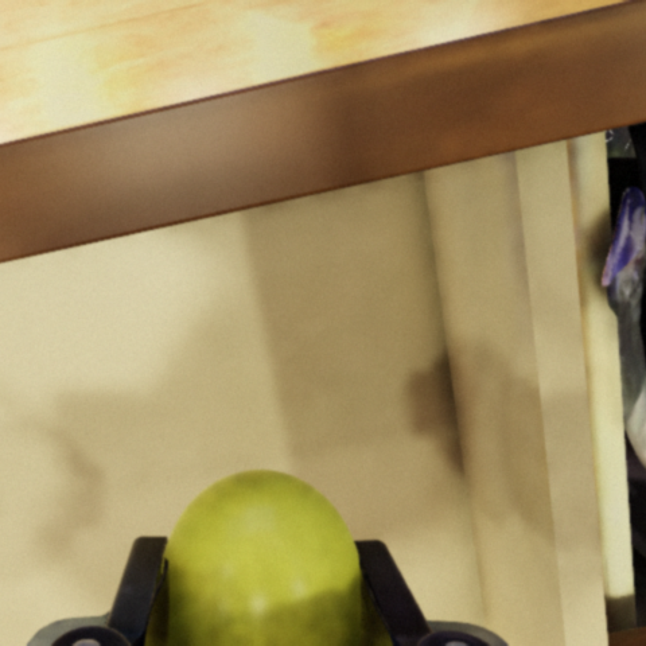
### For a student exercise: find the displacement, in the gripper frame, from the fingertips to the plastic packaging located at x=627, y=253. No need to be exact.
5 inches right, 3 inches up, 4 inches forward

